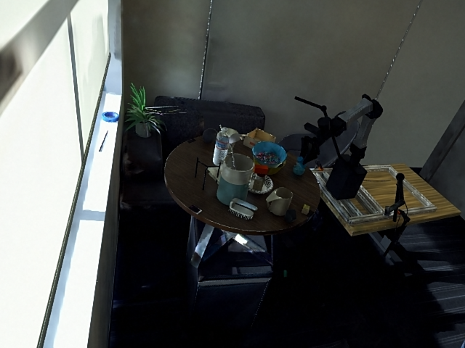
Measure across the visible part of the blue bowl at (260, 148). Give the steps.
True size ≈ 17.4 cm
Edges: (252, 148), (285, 159)
Size in the image = sqrt((285 - 252)^2 + (159 - 148)^2) = 35 px
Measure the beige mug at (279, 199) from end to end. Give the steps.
True size ≈ 12.2 cm
Edges: (272, 212), (286, 188)
Size in the image = sqrt((286 - 272)^2 + (212 - 188)^2) = 28 px
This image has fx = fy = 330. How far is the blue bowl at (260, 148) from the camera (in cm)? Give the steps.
Depth = focal length * true size / size in the image = 330 * 17.4 / 35 = 164.1 cm
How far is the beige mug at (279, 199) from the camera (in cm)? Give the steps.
Depth = focal length * true size / size in the image = 330 * 12.2 / 28 = 143.8 cm
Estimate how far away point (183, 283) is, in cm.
220.8
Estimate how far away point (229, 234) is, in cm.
184.0
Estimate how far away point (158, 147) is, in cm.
241.2
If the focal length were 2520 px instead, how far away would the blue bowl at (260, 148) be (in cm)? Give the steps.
Depth = focal length * true size / size in the image = 2520 * 17.4 / 35 = 1252.8 cm
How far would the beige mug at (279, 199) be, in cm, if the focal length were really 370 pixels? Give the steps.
Depth = focal length * true size / size in the image = 370 * 12.2 / 28 = 161.2 cm
